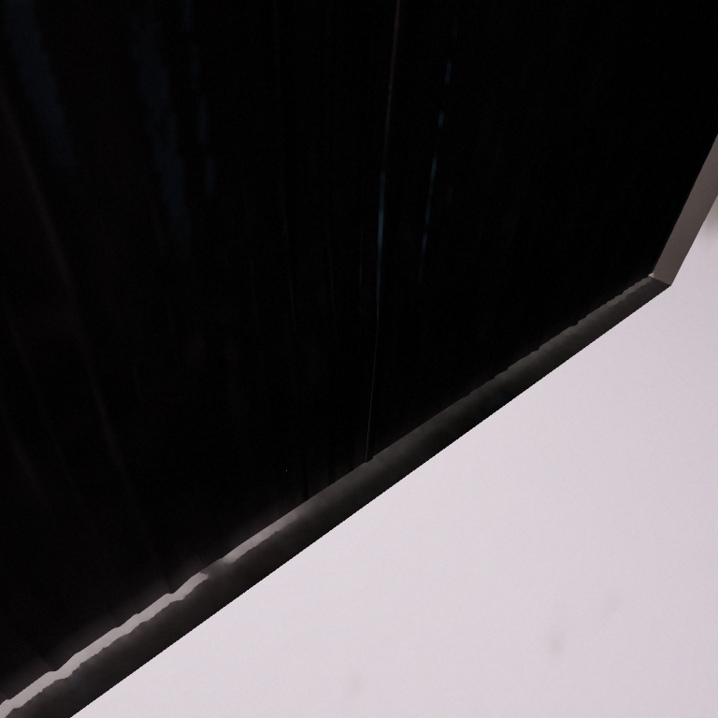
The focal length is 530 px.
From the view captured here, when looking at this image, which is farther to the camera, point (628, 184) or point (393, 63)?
point (628, 184)

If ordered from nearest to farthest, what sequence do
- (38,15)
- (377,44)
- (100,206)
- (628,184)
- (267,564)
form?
1. (38,15)
2. (100,206)
3. (377,44)
4. (267,564)
5. (628,184)

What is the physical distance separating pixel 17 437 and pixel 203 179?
57.5cm

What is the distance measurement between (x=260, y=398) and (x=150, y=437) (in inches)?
11.24

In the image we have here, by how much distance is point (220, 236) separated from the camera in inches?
40.91

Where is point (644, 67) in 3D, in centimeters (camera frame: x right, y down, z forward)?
(94.9, -96.7, 175.1)

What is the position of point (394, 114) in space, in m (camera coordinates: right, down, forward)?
(0.078, -0.531, 1.145)

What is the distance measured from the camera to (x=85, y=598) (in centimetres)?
131.0

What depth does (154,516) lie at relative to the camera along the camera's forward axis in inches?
51.47

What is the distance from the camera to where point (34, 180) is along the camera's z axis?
0.76 m

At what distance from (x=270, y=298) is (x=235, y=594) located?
0.93m

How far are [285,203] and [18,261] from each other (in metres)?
0.49

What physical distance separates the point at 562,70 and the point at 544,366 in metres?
1.32

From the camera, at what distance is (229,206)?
3.344 ft

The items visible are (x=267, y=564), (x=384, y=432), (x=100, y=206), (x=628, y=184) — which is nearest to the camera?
(x=100, y=206)

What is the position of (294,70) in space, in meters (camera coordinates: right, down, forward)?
(-0.115, -0.517, 0.945)

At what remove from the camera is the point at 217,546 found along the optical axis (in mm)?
1575

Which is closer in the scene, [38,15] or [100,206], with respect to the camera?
[38,15]

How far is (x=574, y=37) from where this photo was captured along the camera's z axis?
141.7cm

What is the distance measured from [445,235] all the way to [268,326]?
61.3cm

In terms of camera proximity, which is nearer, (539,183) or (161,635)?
(161,635)

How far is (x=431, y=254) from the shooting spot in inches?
60.48

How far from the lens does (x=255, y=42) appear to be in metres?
0.88
